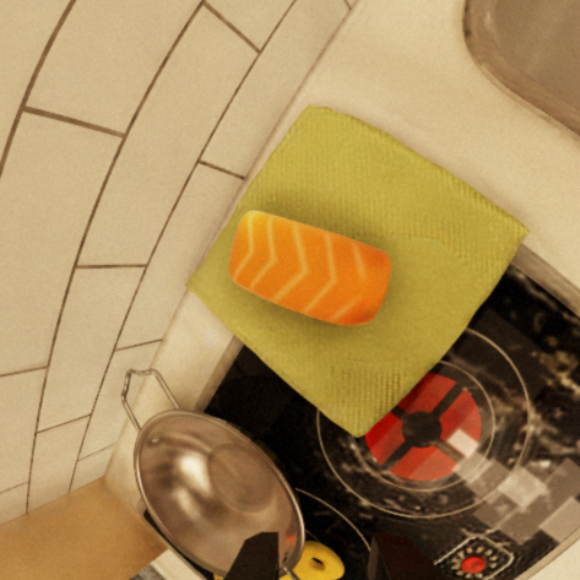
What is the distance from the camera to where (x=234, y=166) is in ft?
0.520

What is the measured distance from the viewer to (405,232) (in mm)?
133

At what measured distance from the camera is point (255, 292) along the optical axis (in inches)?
5.29

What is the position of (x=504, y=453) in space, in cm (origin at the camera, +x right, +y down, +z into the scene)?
(8.7, 6.6, 12.3)

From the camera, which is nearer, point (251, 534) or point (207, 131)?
point (207, 131)

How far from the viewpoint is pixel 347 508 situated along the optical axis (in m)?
0.153

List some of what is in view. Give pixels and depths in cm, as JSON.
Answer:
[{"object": "metal container", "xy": [237, 499], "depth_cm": 17.8}]

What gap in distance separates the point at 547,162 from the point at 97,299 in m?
0.187

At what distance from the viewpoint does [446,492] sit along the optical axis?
0.438 ft

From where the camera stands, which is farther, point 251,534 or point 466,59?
point 251,534

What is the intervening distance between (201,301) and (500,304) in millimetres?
133

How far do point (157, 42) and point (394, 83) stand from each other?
0.098 m

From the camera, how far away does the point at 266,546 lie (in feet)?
0.335

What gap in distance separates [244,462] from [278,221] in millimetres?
122

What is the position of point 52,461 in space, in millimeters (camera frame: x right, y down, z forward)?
(-139, 101, 171)

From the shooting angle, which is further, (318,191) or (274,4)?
(318,191)

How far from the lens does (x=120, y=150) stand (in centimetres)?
10.5

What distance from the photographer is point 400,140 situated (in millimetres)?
139
